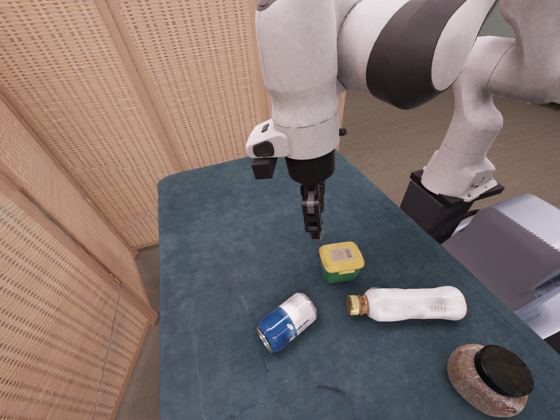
real distance the point at column 98, row 383 to the white bottle at pixel column 394, row 309 (inches) = 42.9
real distance the jar at pixel column 465, row 366 to the point at column 343, row 251 (inches) = 10.6
real distance the point at column 332, row 36 to the point at column 552, row 295 (inches) = 39.3
real distance the point at column 60, row 337 to the point at column 468, row 64 (inches) = 53.9
nearer the camera, the point at column 60, row 337 or the jar at pixel column 465, row 366 = jar at pixel column 465, row 366
more remote of the point at column 332, row 36 and the white bottle at pixel column 394, row 309 = white bottle at pixel column 394, row 309
